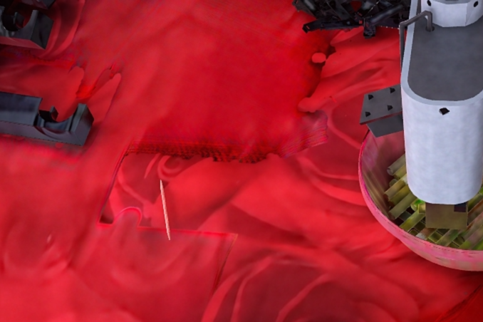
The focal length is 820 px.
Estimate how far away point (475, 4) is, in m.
0.447
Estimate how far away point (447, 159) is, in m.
0.451
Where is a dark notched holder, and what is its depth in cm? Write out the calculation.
Position in the image: (1, 111)
Opposite edges: (35, 138), (41, 97)
Size in the image = sqrt((41 - 35)^2 + (138 - 97)^2) = 41 px
Physical size ≈ 3.7 cm
Distance = focal length * physical size / size in the image = 820 * 3.7 / 41 = 74.0 cm
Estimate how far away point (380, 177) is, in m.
0.647
